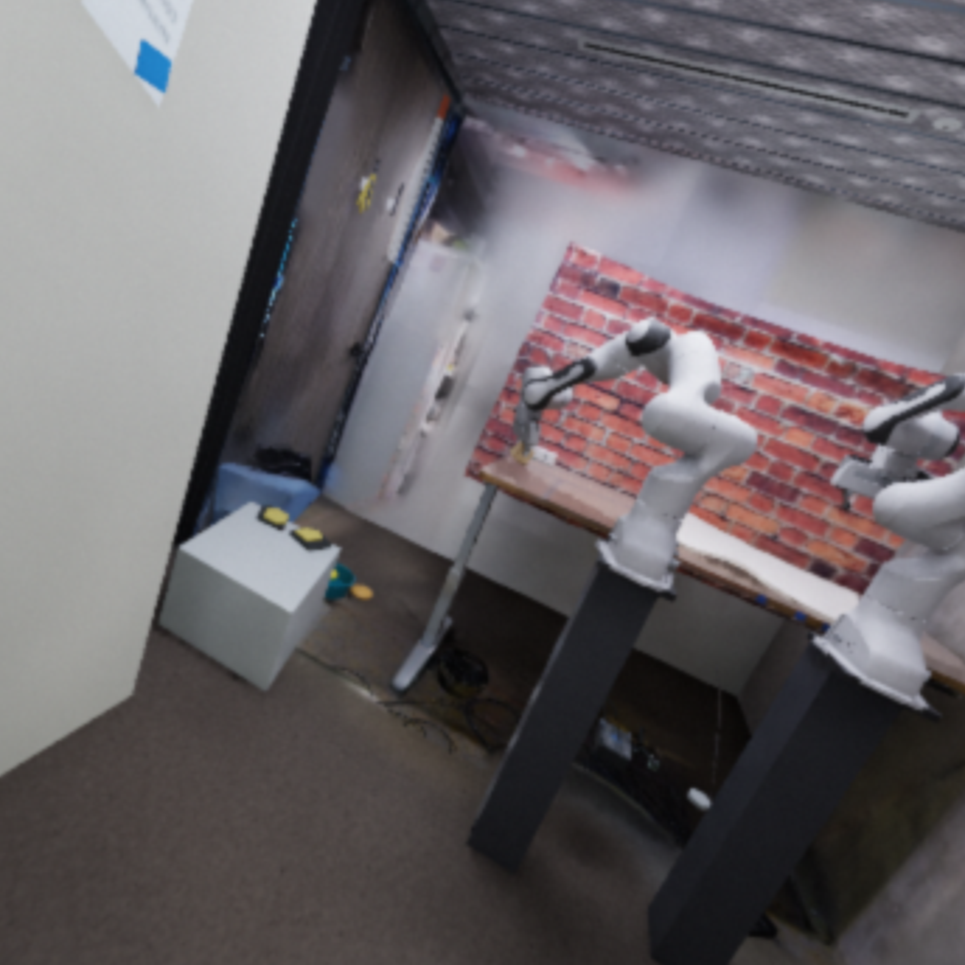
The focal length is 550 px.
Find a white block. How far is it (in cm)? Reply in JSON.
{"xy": [256, 584], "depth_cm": 173.4}
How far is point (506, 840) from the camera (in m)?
1.429
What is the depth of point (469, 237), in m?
3.080
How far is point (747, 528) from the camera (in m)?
2.160
